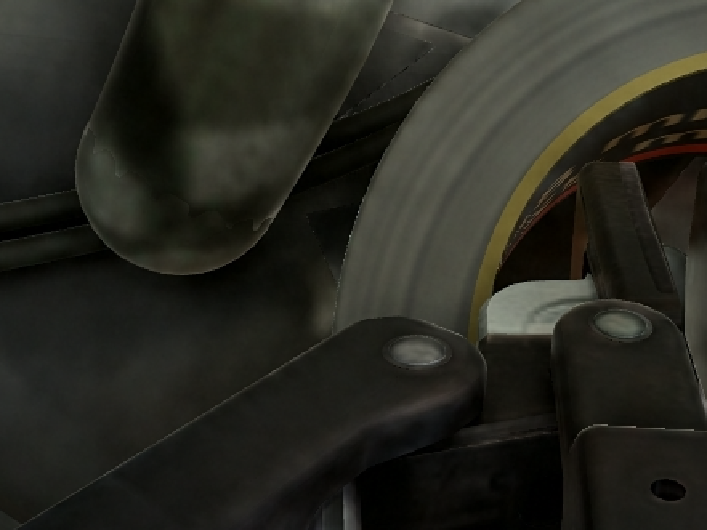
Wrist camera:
- Work out how far the surface at <276, 260> is from the surface at <424, 271>. No need to be exact.
- They're about 6 cm apart.
- The surface at <167, 13> closer than 44 cm to the lens?
- Yes.
- What distance is the surface at <339, 58> from the camera at? No need to be exact.
- That's 19 cm.
- Tell me the distance from the camera to the surface at <424, 271>. No need to be exact.
- That's 17 cm.
- How far does the surface at <638, 98> lie from the point of view of this shot? No need to be exact.
- Close to 17 cm.
- Estimate the real-world distance between the surface at <339, 58> and the surface at <186, 356>. No need to be exact.
- Approximately 6 cm.
- depth from camera for the surface at <494, 305>
No need to be exact.
- The camera is 14 cm from the surface at <494, 305>.
